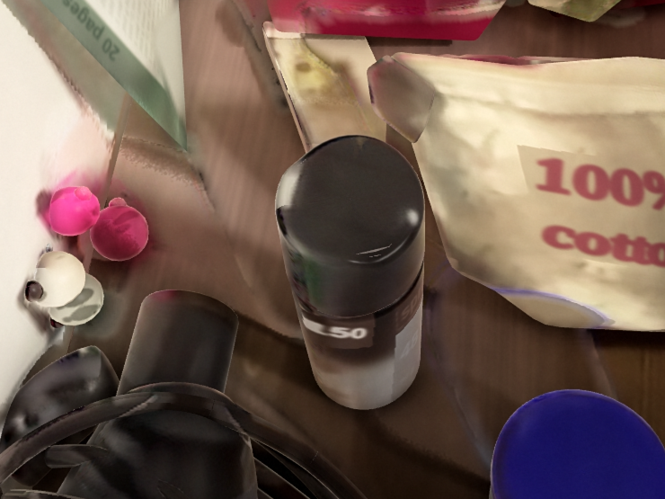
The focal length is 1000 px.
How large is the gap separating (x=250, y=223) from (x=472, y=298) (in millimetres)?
100

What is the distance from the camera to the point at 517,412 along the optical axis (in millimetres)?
332

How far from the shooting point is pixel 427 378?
1.297 ft

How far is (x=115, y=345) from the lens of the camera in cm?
41.2

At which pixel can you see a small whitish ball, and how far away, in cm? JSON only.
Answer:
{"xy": [82, 298], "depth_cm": 40.1}

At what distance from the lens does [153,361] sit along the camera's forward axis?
1.172ft

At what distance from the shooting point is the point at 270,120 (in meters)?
0.456

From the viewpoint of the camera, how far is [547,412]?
0.330m

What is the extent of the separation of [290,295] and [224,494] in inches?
4.43

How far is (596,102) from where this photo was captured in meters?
0.314

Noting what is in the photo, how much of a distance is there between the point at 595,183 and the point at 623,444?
0.087 metres

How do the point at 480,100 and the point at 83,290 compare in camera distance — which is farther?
the point at 83,290

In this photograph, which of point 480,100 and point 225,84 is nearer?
point 480,100

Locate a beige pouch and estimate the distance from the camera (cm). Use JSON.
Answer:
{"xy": [554, 142], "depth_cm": 31.2}

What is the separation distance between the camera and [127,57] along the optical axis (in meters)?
0.398

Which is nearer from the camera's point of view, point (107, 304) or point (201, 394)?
point (201, 394)

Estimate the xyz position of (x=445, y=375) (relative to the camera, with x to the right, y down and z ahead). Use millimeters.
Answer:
(45, 50, 395)

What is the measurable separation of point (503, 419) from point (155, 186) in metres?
0.181

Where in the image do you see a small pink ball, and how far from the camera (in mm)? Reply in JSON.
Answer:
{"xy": [68, 209], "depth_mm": 396}

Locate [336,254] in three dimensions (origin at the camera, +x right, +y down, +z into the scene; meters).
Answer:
(0.001, 0.001, 0.275)
